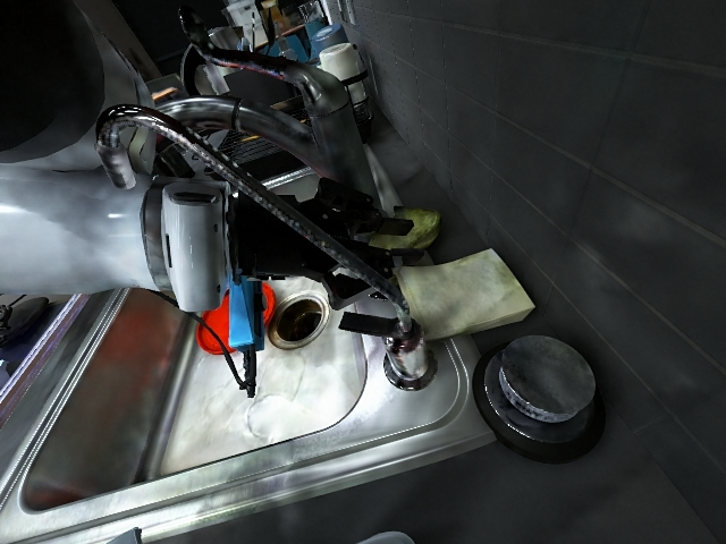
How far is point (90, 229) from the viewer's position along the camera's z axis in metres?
0.170

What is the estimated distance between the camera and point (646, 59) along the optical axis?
10.5 centimetres

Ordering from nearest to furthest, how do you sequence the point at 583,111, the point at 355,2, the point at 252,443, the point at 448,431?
the point at 583,111, the point at 448,431, the point at 252,443, the point at 355,2

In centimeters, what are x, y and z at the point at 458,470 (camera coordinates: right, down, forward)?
(6.6, 13.6, 19.1)

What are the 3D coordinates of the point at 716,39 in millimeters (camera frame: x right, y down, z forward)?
(107, -71, 85)

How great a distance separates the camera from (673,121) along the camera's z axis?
0.102 metres

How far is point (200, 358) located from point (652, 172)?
0.581 metres

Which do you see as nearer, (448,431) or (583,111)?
(583,111)

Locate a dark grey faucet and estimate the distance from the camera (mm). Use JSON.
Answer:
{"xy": [315, 94], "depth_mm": 250}

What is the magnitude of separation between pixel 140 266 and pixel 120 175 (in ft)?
0.210

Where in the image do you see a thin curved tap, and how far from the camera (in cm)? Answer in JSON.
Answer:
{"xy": [117, 117], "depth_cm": 11.6}

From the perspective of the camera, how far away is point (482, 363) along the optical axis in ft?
0.724

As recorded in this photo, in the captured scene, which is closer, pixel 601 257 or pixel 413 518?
pixel 601 257

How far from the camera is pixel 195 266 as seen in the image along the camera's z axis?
0.498 feet

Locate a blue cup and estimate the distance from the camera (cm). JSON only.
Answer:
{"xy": [323, 39], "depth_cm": 57.1}

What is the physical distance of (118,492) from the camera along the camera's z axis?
0.242 meters

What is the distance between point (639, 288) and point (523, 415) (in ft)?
0.346

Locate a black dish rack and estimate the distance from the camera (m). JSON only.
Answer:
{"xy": [345, 83], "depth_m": 0.477}

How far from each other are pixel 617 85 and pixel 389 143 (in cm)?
47.2

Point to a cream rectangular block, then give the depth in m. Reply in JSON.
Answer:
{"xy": [470, 304], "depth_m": 0.242}

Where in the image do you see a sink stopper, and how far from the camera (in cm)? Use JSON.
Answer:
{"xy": [545, 390], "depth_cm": 16.8}

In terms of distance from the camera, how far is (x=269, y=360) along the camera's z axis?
452mm

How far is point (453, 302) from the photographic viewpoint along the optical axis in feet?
0.801
